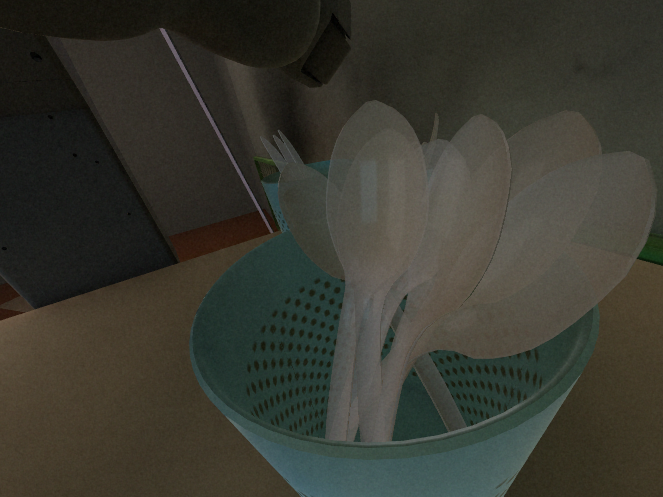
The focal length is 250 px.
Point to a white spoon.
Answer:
[441,259]

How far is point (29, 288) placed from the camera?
0.369 m

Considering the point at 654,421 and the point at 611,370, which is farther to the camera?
the point at 611,370

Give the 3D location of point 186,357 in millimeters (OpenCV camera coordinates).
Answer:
(-118, 92, 208)

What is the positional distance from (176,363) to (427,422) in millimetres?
193

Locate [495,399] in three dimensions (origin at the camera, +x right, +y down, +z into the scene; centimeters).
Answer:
(6.1, 5.7, 8.6)

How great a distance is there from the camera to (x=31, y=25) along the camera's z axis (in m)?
0.096

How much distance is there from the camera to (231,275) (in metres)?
0.080

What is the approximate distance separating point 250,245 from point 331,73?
27.3 cm

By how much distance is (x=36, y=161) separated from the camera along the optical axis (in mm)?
347

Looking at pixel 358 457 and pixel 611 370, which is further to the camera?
pixel 611 370

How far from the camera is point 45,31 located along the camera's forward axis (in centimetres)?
10.0

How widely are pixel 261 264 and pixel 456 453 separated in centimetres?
7.9

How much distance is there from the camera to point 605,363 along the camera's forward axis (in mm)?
130

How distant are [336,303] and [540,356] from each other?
0.262ft

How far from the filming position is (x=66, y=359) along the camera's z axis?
0.239m

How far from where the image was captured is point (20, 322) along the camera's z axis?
12.85 inches

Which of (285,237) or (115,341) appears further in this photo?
(115,341)
